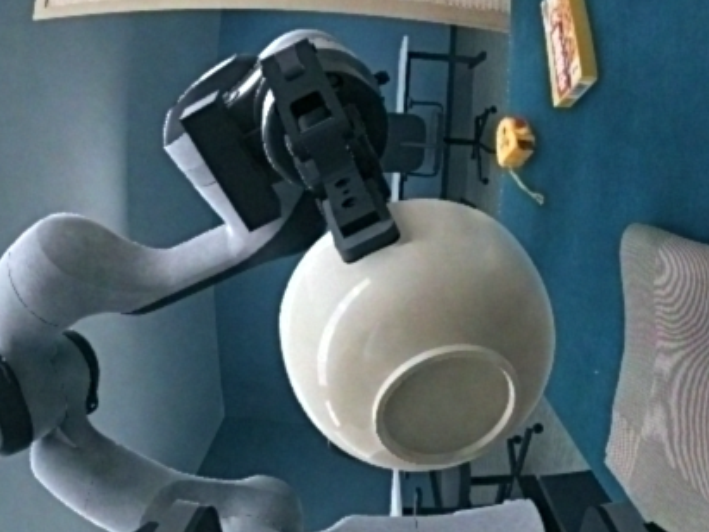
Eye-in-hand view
How far is the cream bowl at pixel [426, 373] located from the yellow food box at pixel [568, 50]? Report lengths in inches. Leave out the unit. 17.0
Estimate the camera's range to the yellow tape measure. Report lengths in inches. Leave out the unit. 24.6
check: width of the cream bowl < 1.7 inches? True or false? False.
I'd like the distance from the camera to the yellow food box. Report lengths in inches. Leave out the unit. 18.3
